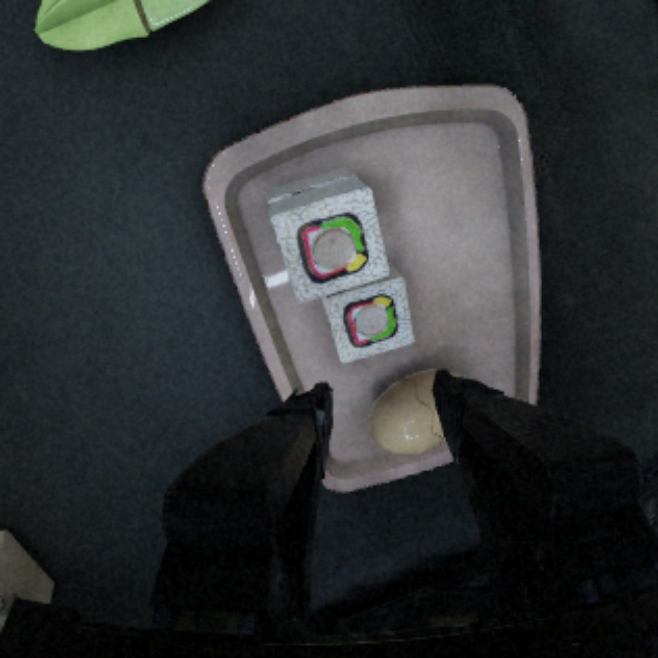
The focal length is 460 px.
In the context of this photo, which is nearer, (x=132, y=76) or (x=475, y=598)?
(x=132, y=76)

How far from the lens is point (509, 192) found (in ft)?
0.697

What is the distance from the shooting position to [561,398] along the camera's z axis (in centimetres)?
29.7

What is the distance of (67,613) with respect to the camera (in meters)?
0.061

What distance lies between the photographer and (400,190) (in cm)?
20.6

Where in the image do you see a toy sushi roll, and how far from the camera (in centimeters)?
(336, 248), 16.9 centimeters

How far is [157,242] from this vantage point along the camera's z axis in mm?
201

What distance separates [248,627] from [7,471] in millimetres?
276

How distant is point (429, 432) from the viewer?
0.226 meters

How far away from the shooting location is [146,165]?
18.3cm

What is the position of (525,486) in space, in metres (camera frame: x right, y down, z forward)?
(0.038, 0.030, 0.079)

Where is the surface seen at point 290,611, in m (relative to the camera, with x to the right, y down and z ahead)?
(-0.008, 0.053, 0.076)

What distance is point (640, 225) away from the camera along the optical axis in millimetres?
239

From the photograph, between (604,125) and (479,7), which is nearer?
(479,7)

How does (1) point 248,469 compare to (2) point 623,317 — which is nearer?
(1) point 248,469

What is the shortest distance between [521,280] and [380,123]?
0.114 m

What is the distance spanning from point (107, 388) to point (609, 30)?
331mm
